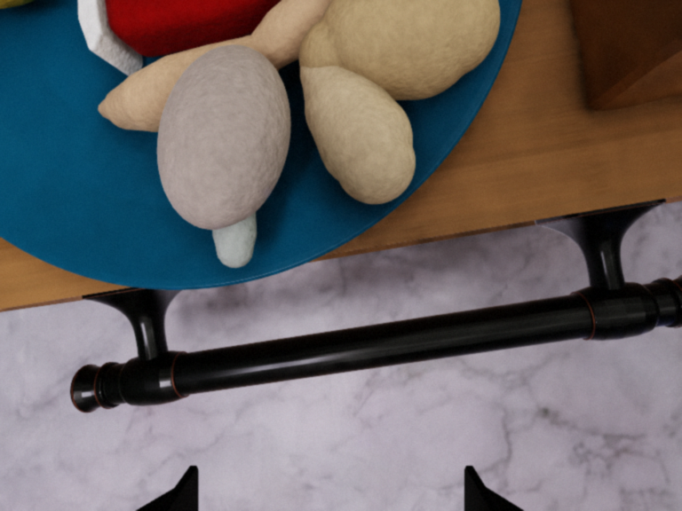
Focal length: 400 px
Which is at less depth: point (101, 235) or point (496, 476)?
=> Point (101, 235) is closest.
For this photo, is point (415, 401) or point (313, 144) closer to the camera?
=> It looks like point (313, 144) is nearer.
Point (420, 294) is how far from the camera?
=> Its depth is about 29 centimetres.
Give me the depth of point (448, 74).
=> I'd say 12 centimetres.
Could you estimate how far point (172, 334) is from the camera?
=> About 30 centimetres.
If you measured straight from point (496, 476) to point (448, 74) with a ruler, what would you get?
=> ~28 centimetres
Roughly how far is point (313, 144) from point (420, 294) in the actual scene?
=> Around 16 centimetres.
